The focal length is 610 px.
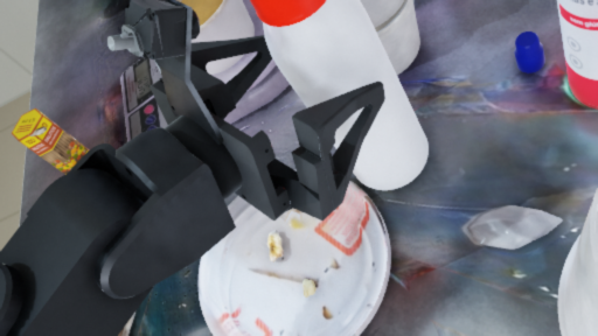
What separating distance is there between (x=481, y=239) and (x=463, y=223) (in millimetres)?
22

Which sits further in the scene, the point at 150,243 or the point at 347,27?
the point at 347,27

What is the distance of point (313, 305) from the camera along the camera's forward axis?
0.47 metres

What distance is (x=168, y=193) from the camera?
12.47 inches

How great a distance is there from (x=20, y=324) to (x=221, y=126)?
0.14m

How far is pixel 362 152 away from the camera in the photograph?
1.474 ft

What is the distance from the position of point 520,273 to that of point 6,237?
201.9 centimetres

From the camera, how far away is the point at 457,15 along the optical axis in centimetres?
56.3

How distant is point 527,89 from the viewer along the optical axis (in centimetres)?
49.4

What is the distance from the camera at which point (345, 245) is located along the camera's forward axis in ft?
1.61

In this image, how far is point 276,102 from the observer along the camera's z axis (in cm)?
60.6

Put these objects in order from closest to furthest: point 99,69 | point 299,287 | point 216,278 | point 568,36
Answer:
point 568,36 < point 299,287 < point 216,278 < point 99,69

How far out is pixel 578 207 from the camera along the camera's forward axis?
0.43 metres

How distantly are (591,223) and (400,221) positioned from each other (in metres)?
0.33

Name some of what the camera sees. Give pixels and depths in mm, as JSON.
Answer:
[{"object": "food crumb", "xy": [279, 252], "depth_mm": 501}, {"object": "small blue cylinder", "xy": [530, 46], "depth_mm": 476}, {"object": "translucent plastic scrap", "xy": [530, 225], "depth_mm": 431}]

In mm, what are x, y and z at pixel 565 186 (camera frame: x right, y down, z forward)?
(193, 13, 441)

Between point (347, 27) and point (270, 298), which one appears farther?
point (270, 298)

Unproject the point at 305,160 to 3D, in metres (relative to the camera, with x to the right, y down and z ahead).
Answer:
(0.004, -0.004, 0.336)
